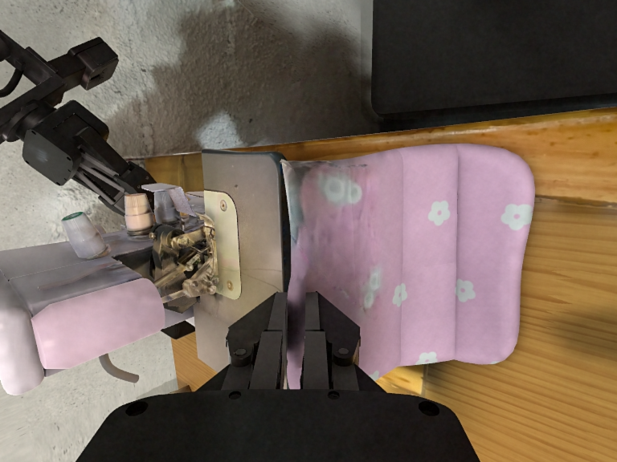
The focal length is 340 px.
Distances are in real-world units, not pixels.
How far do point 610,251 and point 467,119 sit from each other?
87.7 centimetres

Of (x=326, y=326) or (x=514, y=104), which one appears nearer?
(x=326, y=326)

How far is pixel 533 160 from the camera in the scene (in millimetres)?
211

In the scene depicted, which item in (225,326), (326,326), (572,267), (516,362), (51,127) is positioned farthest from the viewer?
(51,127)

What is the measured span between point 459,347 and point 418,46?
29.91 inches

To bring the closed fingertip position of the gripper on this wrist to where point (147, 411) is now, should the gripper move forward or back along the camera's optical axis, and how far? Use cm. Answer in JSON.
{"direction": "back", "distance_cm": 9.7}

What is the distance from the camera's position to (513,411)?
0.813ft

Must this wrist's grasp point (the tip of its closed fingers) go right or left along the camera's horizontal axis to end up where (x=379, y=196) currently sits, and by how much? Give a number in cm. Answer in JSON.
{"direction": "right", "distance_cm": 4.9}

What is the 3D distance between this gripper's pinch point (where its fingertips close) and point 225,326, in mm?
133

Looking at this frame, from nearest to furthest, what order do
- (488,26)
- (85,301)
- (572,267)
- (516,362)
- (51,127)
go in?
1. (85,301)
2. (572,267)
3. (516,362)
4. (51,127)
5. (488,26)

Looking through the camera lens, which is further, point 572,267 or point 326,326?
point 572,267

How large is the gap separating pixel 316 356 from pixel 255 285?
0.133 metres

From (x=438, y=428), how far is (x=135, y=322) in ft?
0.584

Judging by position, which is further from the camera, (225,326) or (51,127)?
(51,127)

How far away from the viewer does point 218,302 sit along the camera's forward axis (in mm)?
287

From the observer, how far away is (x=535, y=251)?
8.65 inches

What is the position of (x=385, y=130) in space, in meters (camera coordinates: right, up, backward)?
(0.254, 0.333, -1.133)

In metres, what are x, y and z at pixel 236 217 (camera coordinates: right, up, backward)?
(-0.052, 0.010, -0.246)

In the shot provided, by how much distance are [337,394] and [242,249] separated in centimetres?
17.6

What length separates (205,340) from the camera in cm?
31.5

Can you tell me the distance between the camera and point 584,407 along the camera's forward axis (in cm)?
21.8

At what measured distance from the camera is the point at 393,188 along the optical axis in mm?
215

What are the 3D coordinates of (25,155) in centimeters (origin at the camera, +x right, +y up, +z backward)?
(-29.4, 7.9, -35.5)

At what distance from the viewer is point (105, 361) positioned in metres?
0.218

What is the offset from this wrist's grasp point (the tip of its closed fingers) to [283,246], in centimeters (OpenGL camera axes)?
(-1.0, 3.4, -4.5)

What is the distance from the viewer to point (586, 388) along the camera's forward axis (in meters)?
0.215

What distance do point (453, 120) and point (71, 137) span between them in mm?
947
